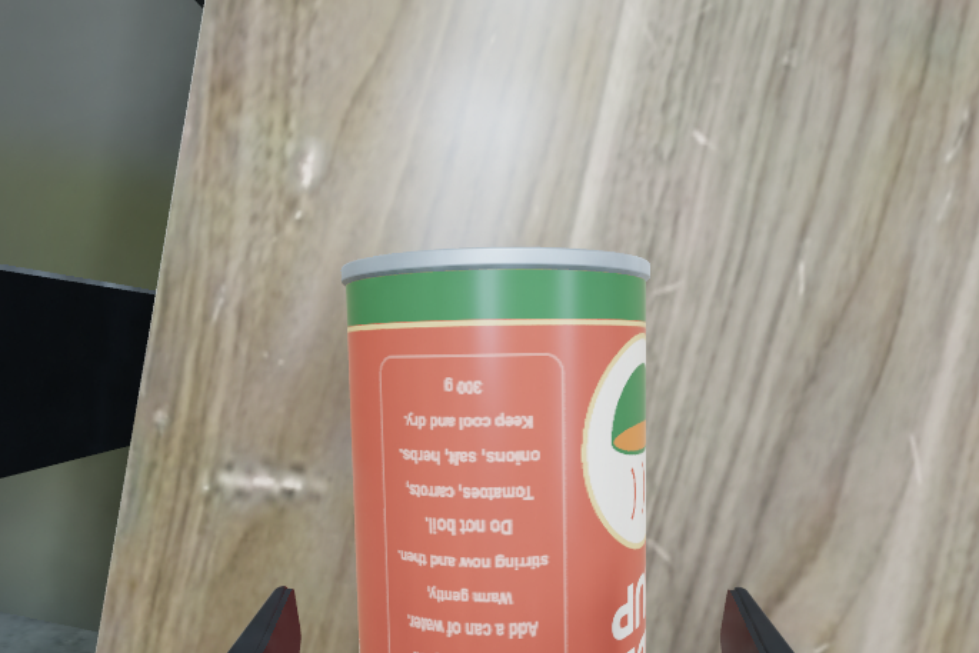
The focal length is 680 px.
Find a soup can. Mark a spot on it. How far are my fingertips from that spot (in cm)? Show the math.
Where the fingertips would meet: pixel (510, 613), depth ≈ 12.0 cm
Soup can: pixel (528, 406), depth ≈ 12.2 cm
Forward = object depth − fingertip depth = 12.2 − 12.0 = 0.2 cm
Right of the fingertips ≈ 0.3 cm
Down from the fingertips ≈ -3.6 cm
Total distance = √(forward² + right² + down²) = √(0.2² + 0.3² + (-3.6)²) = 3.6 cm
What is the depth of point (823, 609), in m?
0.193
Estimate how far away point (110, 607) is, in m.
0.193
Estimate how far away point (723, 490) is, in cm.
19.0
